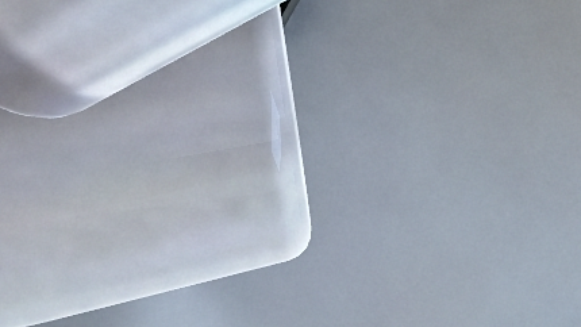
How far away from the viewer does the point at (x=379, y=281) sit?
The depth is 59.3 cm.
Does the point at (x=199, y=185) appear deeper in the image than the point at (x=147, y=318)? True or false?
false
Give me the depth of the point at (x=180, y=2).
It's roughly 34.1 cm from the lens.
What's the range from the camera to the point at (x=39, y=215)?
Somewhere near 43.8 cm.
Find the distance between the point at (x=69, y=212) and the camera.
Approximately 43.8 cm.
Depth reading at the point at (x=264, y=139)?
It's 43.9 cm away.
